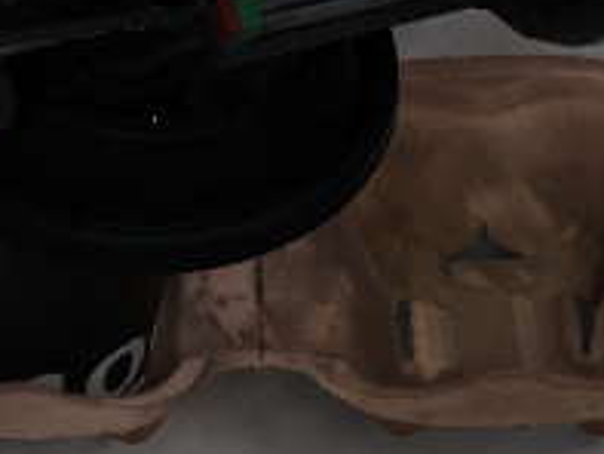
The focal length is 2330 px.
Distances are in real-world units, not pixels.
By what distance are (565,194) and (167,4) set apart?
27.3 centimetres

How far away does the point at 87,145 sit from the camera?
379 mm

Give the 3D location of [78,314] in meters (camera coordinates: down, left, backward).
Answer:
(0.019, 0.048, -0.500)

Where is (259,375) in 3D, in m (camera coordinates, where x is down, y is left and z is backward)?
(0.035, 0.010, -0.557)

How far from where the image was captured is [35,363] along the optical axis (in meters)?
0.511

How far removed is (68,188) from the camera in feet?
1.267

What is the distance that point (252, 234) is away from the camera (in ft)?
1.268

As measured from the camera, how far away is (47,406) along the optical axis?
19.67 inches

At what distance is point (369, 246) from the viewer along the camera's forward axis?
0.576 meters

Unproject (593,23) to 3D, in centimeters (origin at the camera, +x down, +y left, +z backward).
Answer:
(-2.1, -3.0, -24.7)

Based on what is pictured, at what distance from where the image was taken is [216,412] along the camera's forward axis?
21.63 inches

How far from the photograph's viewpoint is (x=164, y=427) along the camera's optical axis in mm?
545

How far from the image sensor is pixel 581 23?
24.9 centimetres
